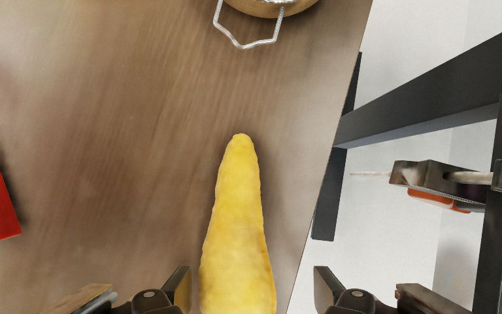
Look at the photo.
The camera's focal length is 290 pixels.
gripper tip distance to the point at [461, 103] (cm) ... 32.7
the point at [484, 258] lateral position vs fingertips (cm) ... 15.0 right
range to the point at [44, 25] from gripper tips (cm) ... 19.5
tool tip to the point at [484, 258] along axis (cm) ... 2.8
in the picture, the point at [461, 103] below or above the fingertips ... above
